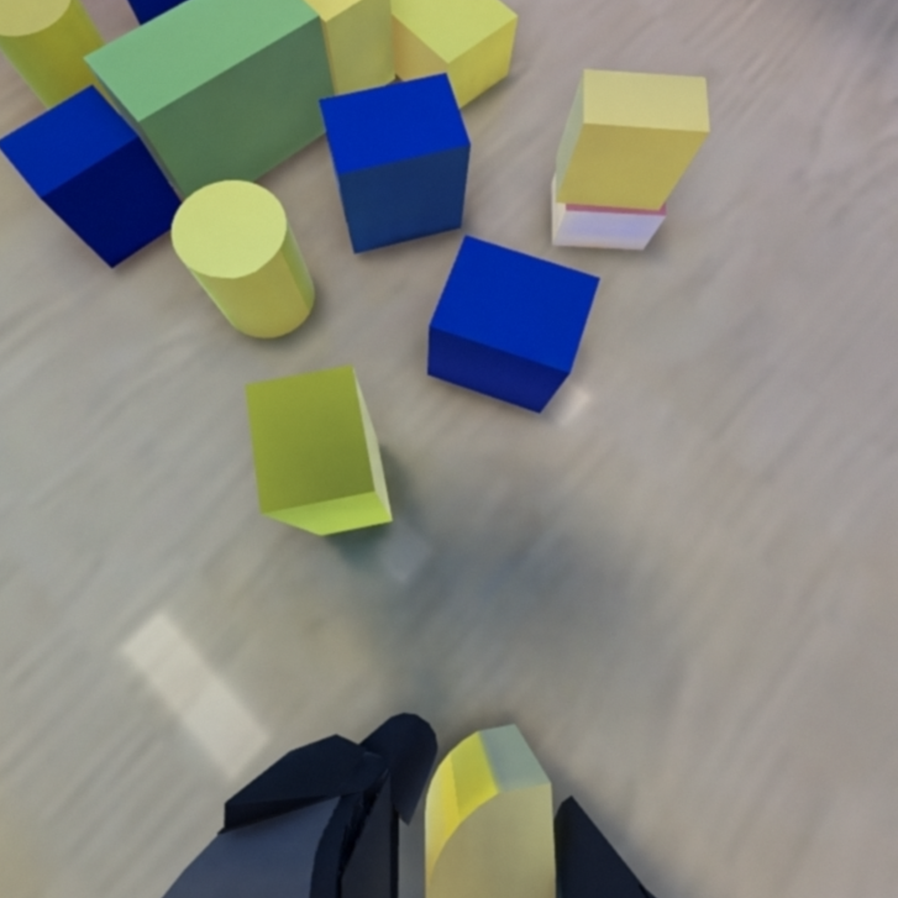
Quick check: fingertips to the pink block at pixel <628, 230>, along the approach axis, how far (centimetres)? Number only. 6.2
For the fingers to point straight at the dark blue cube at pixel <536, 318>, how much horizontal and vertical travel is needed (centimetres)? right: 1.8; up: 10.4
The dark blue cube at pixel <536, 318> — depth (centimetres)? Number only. 11.8
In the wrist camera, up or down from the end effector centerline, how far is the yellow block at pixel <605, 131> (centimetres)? up: 14.9
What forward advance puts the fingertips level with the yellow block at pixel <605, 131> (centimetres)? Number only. 3.2
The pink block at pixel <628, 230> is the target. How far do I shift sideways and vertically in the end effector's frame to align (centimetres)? right: 5.3; up: 13.9
